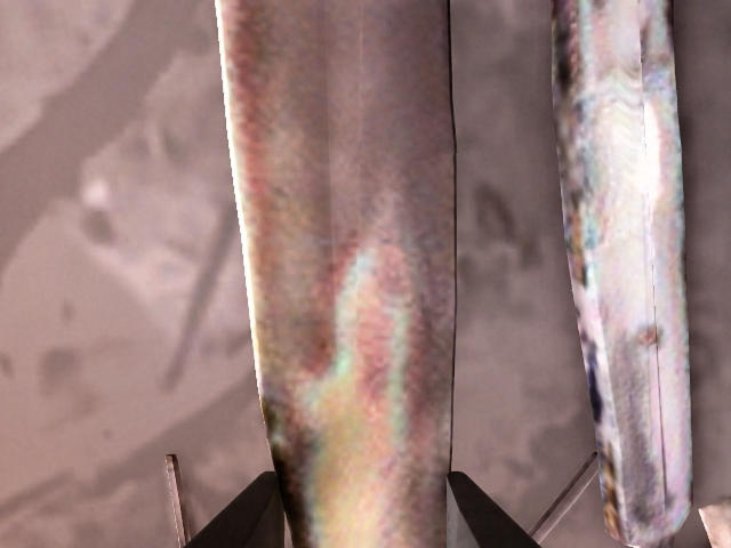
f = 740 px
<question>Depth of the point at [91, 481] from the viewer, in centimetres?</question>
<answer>About 16.8 centimetres.</answer>
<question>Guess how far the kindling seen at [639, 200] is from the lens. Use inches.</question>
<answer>Its depth is about 6.1 inches.</answer>
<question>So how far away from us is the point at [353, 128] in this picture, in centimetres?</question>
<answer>About 11.1 centimetres.</answer>
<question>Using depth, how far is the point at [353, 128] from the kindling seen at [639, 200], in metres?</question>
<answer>Straight line: 0.074 metres.</answer>
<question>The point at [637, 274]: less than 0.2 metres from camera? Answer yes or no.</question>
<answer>yes</answer>
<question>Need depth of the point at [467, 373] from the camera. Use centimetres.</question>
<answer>It's about 17.1 centimetres away.</answer>
